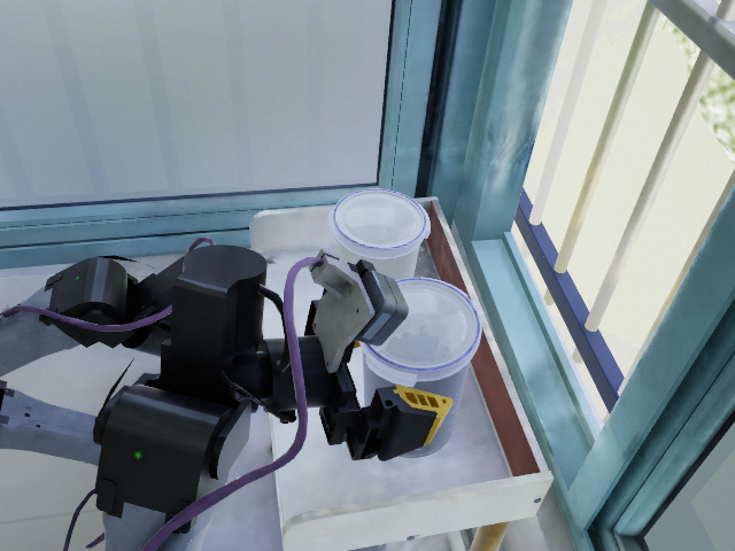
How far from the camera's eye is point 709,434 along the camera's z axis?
1.770 ft

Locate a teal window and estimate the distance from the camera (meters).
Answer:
[729,245], 0.455 meters

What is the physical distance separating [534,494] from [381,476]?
14.4 centimetres

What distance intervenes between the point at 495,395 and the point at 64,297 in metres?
0.453

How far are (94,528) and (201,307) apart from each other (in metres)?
1.300

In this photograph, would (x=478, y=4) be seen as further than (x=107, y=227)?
No

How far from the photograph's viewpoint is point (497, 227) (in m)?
1.030

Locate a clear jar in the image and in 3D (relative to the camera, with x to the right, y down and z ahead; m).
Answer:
(381, 370), at (0.011, 0.071, 0.513)

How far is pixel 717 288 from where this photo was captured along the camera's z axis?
47.2 cm

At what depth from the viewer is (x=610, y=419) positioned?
64.0cm

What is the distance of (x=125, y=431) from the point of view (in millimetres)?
427

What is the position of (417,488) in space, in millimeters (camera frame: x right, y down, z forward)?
(48, 203, 647)

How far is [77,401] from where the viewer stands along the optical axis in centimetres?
120.0

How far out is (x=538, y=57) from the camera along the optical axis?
32.80 inches

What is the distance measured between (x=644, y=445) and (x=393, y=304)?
301mm

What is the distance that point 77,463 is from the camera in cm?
133.2

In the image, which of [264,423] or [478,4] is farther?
[264,423]

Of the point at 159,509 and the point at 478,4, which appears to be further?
the point at 478,4

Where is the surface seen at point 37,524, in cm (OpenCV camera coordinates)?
(-69.7, 52.5, 146.4)
